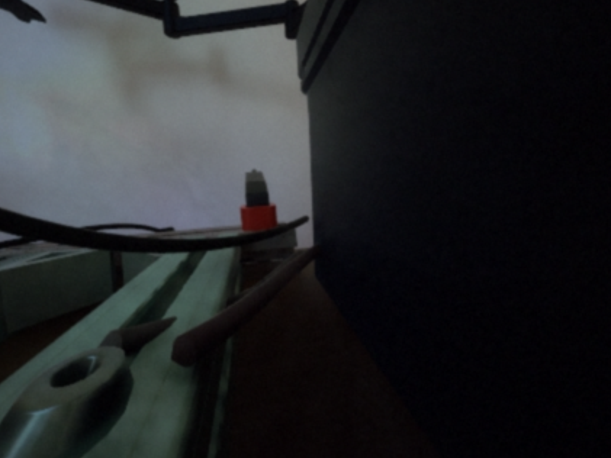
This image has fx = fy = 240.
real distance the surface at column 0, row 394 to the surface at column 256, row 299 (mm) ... 48
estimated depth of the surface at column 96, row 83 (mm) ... 434
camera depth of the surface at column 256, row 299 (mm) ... 66
